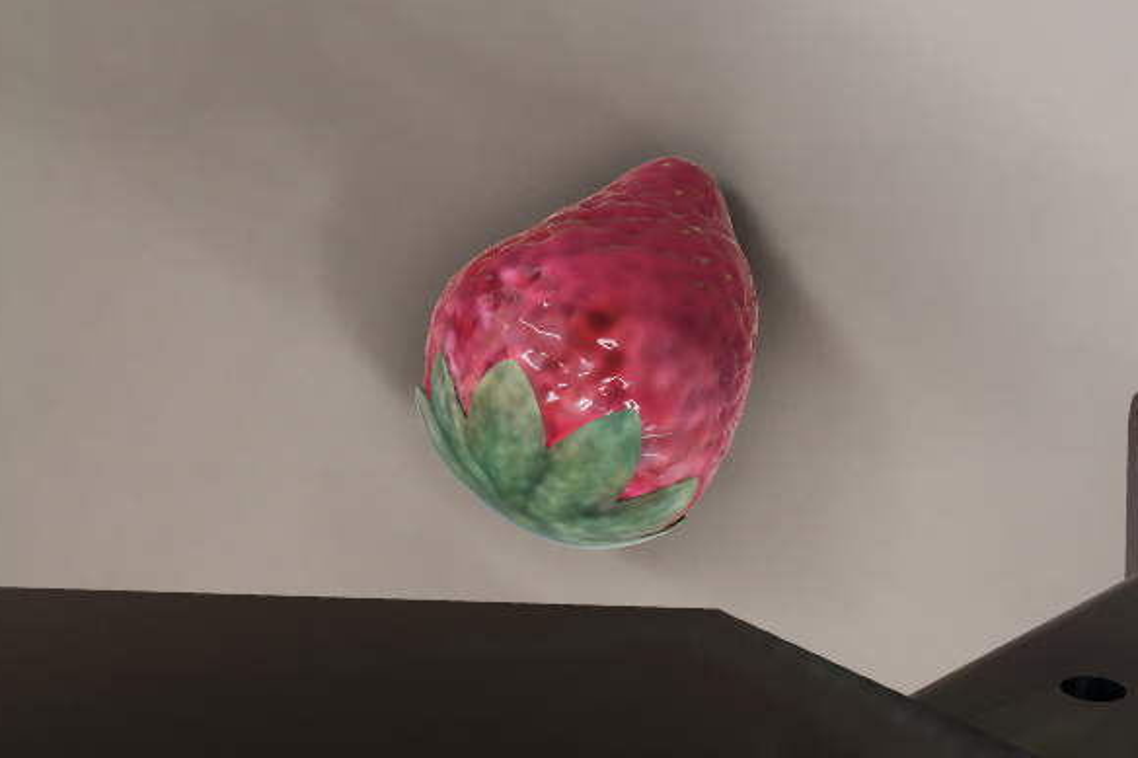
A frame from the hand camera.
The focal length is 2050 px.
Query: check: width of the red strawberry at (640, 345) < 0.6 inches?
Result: No.
